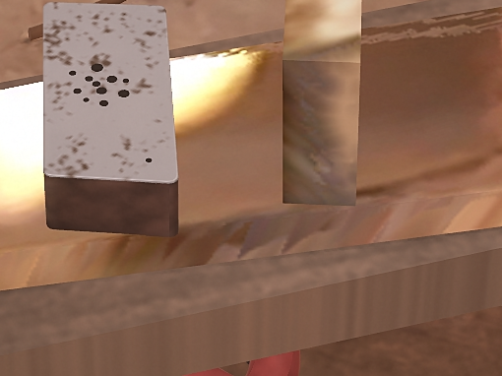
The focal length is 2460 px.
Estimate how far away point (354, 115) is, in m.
1.108
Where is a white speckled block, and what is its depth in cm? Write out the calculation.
Location: (115, 127)
Endpoints: (43, 119), (174, 119)
Apparent size = 174 - 43 = 131 px
True size ≈ 6.1 cm
Depth = focal length × true size / apparent size = 2460 × 6.1 / 131 = 114.5 cm
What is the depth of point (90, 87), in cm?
116.6
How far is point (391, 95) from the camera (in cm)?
121.1
